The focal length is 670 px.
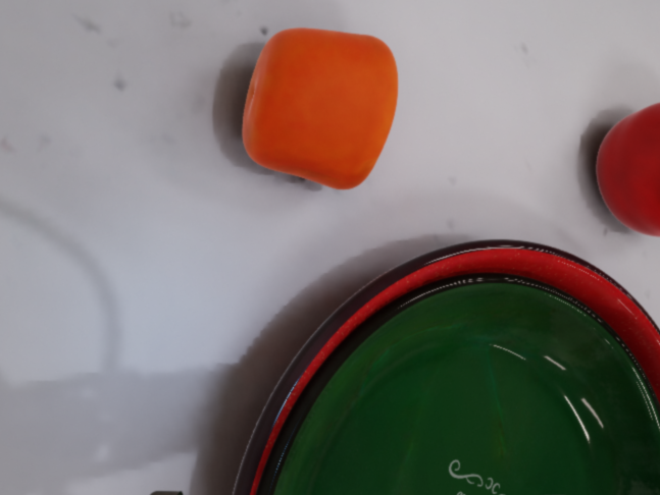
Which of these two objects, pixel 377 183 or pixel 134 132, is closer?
pixel 134 132

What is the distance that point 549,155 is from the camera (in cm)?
35.3

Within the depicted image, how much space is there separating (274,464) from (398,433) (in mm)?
75

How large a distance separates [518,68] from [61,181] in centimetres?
23.2

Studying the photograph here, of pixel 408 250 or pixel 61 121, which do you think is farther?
pixel 408 250

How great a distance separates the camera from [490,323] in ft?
1.028

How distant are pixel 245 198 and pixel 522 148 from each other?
0.504ft

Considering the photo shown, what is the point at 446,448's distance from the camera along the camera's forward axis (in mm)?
308

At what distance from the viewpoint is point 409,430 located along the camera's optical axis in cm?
30.0

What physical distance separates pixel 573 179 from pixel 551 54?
0.229ft

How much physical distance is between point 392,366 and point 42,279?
0.146 metres

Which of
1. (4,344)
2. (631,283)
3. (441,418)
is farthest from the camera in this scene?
(631,283)

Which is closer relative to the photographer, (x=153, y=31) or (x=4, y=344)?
(x=4, y=344)

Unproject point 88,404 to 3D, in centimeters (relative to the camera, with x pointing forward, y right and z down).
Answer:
(25.7, -9.0, 5.8)

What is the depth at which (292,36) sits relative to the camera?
245 millimetres

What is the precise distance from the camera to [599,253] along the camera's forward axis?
0.365 m

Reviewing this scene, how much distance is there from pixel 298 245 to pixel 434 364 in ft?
0.273

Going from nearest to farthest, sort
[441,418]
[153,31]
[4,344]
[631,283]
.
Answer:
[4,344] → [153,31] → [441,418] → [631,283]

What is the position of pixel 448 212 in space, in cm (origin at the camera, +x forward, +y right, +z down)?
(32.5, 5.8, -1.7)

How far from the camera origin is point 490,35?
0.340m

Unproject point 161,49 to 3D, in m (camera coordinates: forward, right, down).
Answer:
(0.271, -0.068, -0.081)

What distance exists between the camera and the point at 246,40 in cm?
28.6

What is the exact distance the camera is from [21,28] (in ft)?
0.822
